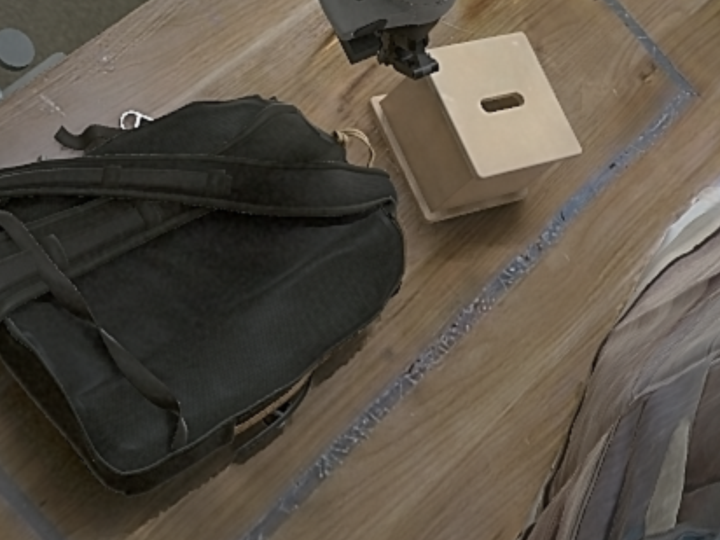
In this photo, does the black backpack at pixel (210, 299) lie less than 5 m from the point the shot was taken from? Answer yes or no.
Yes

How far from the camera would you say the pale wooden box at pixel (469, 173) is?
2.22 m

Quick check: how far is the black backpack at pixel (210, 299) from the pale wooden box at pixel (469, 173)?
0.33 m

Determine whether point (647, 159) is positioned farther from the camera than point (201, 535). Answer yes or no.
Yes

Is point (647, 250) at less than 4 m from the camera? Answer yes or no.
Yes

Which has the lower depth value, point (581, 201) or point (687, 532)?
Point (687, 532)

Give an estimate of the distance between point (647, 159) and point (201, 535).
0.78 m

